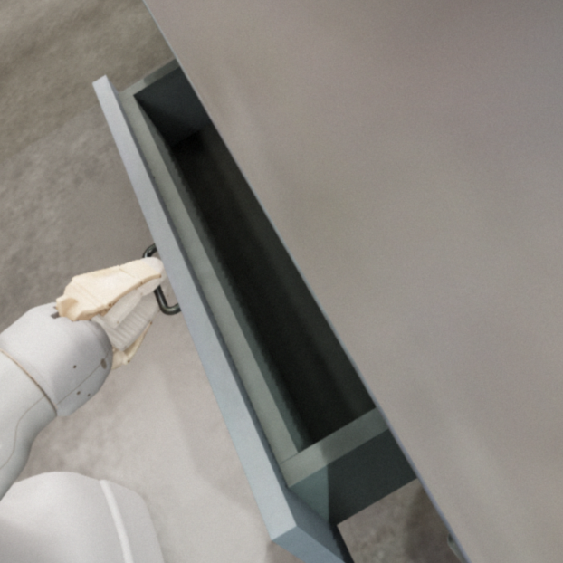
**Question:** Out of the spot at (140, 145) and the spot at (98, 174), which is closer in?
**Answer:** spot at (140, 145)

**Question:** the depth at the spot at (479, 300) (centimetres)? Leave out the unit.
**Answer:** 33.1

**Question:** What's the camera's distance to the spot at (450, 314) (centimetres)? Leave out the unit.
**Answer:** 33.2

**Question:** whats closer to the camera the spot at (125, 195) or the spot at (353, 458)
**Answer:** spot at (353, 458)

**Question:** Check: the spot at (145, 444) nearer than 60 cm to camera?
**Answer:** nope

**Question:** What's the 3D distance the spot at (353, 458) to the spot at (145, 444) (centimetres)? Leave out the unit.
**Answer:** 102.3

